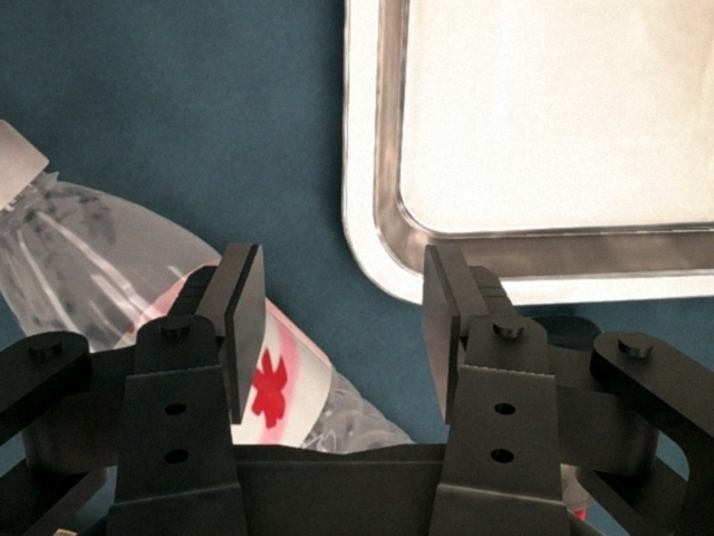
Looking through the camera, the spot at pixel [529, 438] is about 7.9 cm away.
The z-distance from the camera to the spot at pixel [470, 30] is 23.1 cm.
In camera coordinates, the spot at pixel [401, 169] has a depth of 24.6 cm.
